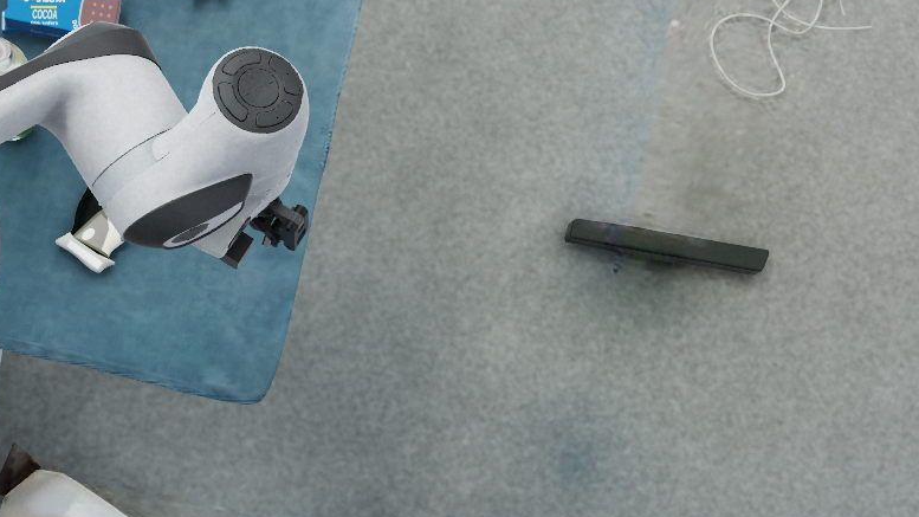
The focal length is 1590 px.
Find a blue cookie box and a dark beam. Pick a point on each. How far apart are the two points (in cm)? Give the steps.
Blue cookie box: pixel (24, 8), depth ≈ 175.3 cm
Dark beam: pixel (680, 245), depth ≈ 256.5 cm
Offset across the image ≈ 93.0 cm
Depth offset = 256.5 - 175.3 = 81.2 cm
Distance = √(offset across the image² + depth offset²) = √(93.0² + 81.2²) = 123.5 cm
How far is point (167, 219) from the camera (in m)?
1.199
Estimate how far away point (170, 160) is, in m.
1.187
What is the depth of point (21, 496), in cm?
232.3
